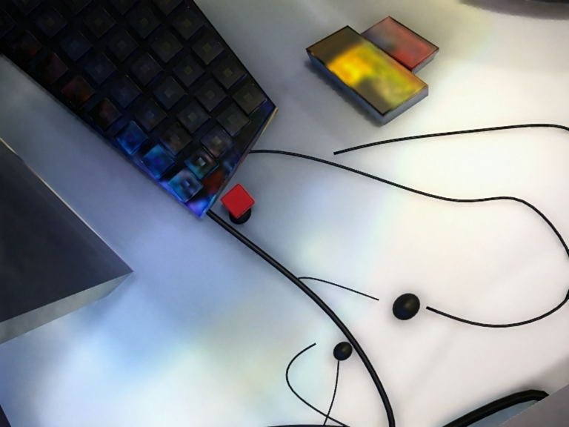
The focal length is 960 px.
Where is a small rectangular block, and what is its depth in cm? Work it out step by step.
Position in the image: (393, 95)
Edge pixels: (327, 36), (409, 108)
Span in the image = √((409 − 327)² + (108 − 36)²) = 109 px
Physical span ≈ 6.0 cm
Distance = focal length × physical span ÷ span in the image = 960 × 6.0 ÷ 109 = 52.8 cm
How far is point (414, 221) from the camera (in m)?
0.54
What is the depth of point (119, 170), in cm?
55.9
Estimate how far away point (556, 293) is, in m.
0.53
